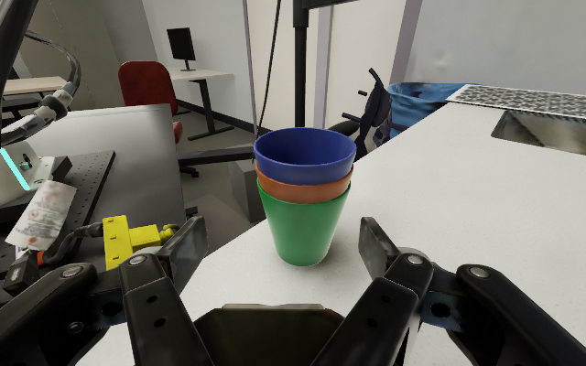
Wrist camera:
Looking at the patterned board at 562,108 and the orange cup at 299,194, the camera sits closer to the orange cup.
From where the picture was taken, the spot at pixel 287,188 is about fifteen centimetres away.
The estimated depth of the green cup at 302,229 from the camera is eighteen centimetres.
